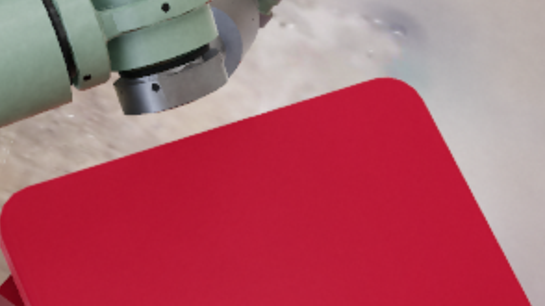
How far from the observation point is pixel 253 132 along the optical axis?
947mm

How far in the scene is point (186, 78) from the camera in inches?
25.82

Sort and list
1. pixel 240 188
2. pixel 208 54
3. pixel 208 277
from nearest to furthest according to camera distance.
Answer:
1. pixel 208 54
2. pixel 208 277
3. pixel 240 188

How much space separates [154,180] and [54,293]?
6.07 inches

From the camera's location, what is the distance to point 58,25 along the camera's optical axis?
0.629 metres

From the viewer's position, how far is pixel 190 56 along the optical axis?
0.663 m

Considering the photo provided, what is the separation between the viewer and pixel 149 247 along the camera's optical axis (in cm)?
84.4

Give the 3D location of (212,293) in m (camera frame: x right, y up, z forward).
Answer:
(-0.055, -0.129, 0.840)

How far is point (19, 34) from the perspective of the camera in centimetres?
60.4

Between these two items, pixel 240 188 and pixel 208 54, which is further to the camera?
pixel 240 188

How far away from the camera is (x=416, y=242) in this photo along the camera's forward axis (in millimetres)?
937

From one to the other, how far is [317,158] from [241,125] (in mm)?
85

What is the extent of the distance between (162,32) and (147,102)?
0.052 m

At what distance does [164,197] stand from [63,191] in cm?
9.6

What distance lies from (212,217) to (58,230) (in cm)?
14.9

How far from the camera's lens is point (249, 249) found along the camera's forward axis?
0.876m

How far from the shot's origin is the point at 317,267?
88.8 centimetres

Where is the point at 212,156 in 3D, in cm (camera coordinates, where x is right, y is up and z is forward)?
(-6.0, -0.4, 91.7)

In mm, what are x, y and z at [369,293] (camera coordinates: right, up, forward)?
(93, -135, 890)

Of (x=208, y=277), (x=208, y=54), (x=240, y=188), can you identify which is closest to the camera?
(x=208, y=54)
